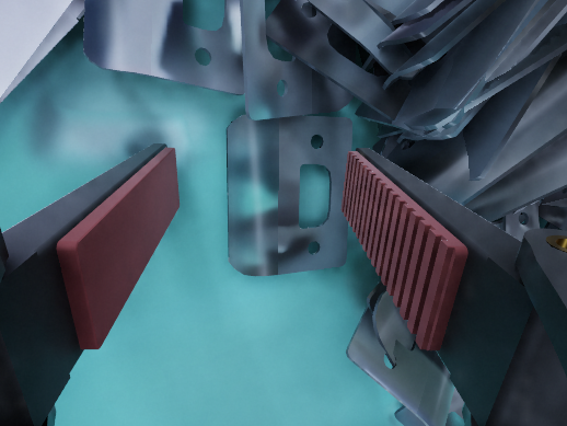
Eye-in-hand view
camera-to-spot at pixel column 218, row 6 distance (metres):
0.120
the spot at pixel column 160, row 147 depth estimate (metres):
0.110
nearest to cam (the spot at pixel column 325, row 303|the spot at pixel column 35, row 0):
spot at pixel column 35, row 0
the spot at pixel column 439, row 154-the spot at pixel column 228, row 287 closer to camera:
spot at pixel column 439, row 154
depth of the spot at pixel column 336, row 396 (metres):
0.160
Euclidean the spot at pixel column 160, row 147–the spot at pixel column 228, row 287 (metres):
0.059
